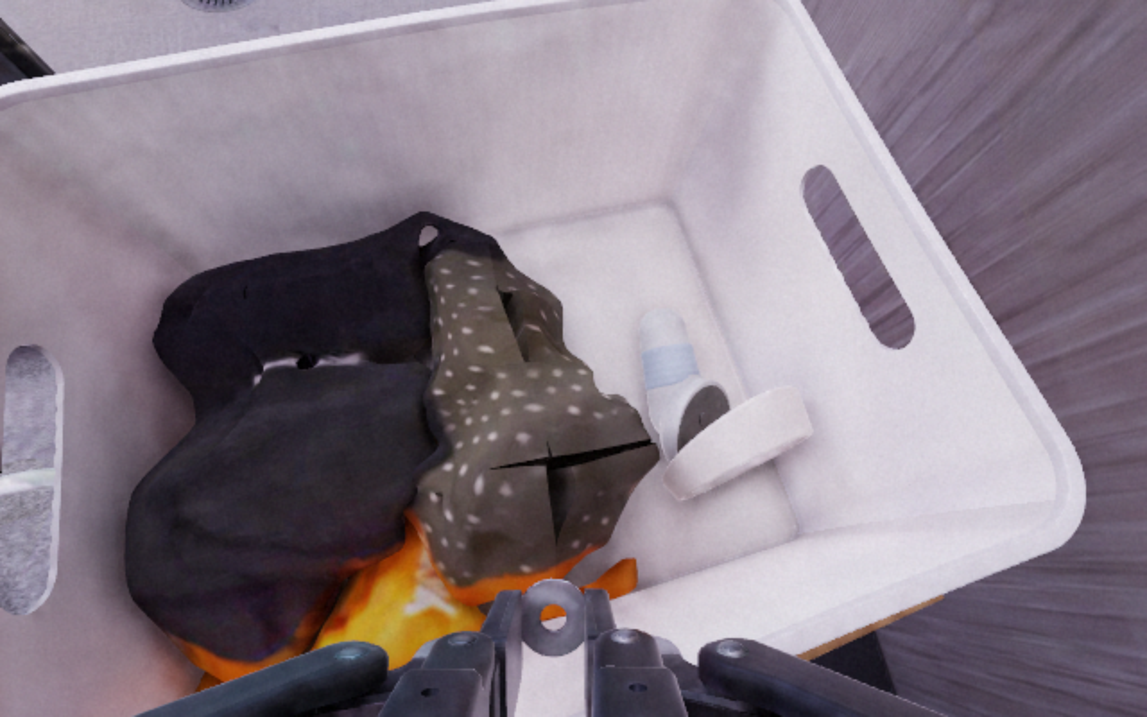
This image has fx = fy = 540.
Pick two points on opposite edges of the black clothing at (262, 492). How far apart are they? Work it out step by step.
True size: about 22.9 cm
Edges: (205, 670), (342, 243)
Size in the image = sqrt((342 - 205)^2 + (670 - 243)^2) = 448 px
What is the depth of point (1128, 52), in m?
0.335
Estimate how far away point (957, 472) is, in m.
0.241
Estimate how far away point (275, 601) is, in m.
0.254
